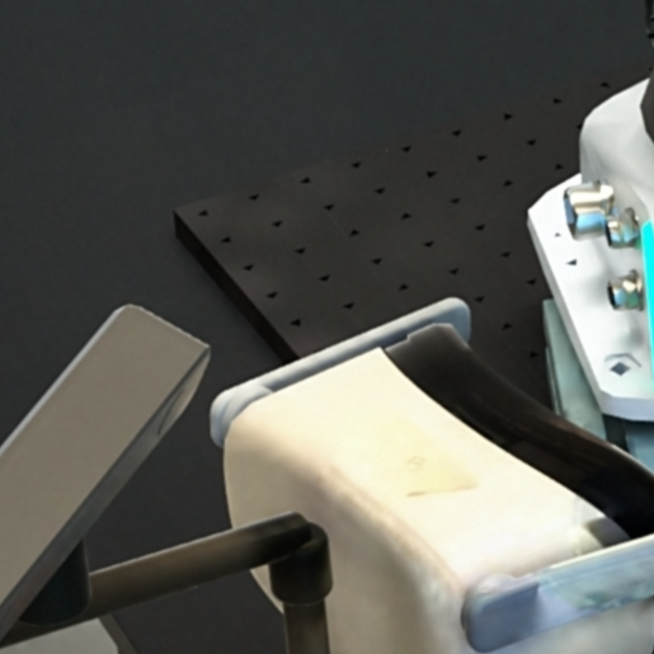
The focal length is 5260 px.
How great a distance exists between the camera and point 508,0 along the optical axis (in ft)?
8.175

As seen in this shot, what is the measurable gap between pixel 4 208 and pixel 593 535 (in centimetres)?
57.2

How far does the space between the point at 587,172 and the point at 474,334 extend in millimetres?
103

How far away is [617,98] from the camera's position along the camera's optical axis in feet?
7.100

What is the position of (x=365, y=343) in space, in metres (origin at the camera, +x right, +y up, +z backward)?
(0.014, -0.006, -1.994)

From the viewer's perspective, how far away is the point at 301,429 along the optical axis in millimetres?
1923

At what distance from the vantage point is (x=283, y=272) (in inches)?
90.28

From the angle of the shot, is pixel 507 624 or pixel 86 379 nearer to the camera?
pixel 86 379

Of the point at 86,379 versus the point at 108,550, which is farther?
the point at 108,550

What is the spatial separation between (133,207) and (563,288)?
0.910 feet

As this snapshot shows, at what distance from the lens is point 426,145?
7.772 ft

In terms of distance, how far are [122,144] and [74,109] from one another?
0.132 feet

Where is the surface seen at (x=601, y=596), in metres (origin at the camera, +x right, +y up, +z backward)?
(0.097, -0.096, -1.865)

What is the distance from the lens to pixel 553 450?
6.214 ft

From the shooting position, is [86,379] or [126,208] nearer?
[86,379]

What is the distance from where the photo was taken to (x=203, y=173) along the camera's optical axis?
7.832ft

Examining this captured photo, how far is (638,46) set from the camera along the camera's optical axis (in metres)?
2.448
